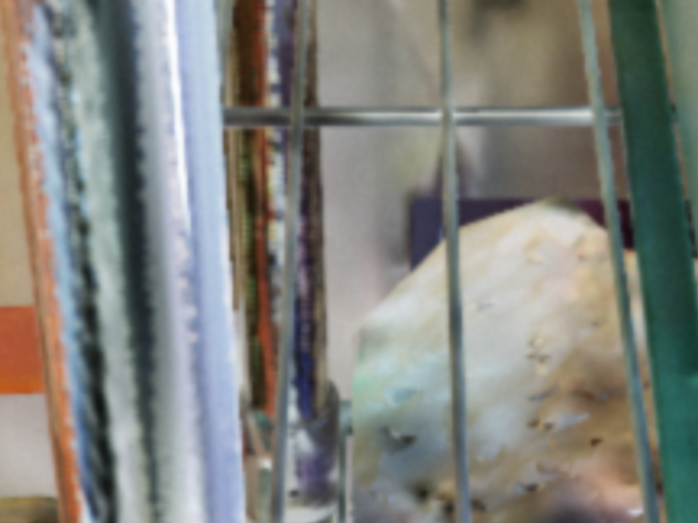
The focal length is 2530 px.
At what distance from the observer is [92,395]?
32.2cm

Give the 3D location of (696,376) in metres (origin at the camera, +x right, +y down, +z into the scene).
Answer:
(0.058, 0.019, 0.423)

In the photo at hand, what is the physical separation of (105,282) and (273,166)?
0.386 meters

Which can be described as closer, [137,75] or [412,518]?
[137,75]

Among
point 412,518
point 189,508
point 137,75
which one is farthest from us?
point 412,518

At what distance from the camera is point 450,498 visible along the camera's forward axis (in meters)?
0.543

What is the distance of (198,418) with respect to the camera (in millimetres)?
328

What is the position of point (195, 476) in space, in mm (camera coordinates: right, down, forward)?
(-20, 28, 333)

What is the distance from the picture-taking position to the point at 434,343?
1.913 feet

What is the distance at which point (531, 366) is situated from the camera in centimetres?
58.6

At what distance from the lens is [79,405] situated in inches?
12.79

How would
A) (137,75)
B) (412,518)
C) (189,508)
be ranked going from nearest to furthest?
(137,75), (189,508), (412,518)

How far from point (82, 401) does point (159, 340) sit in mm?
15

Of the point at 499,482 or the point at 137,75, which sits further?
the point at 499,482

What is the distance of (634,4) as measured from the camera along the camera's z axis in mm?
526

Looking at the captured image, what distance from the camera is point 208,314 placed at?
0.320 meters

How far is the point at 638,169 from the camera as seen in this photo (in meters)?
0.475

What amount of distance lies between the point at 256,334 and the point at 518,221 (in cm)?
12.9

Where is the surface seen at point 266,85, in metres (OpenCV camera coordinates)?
(-0.022, -0.047, 0.680)

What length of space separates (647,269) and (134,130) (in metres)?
0.171

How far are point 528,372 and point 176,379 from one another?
10.63 inches

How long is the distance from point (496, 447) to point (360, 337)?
5.0 cm
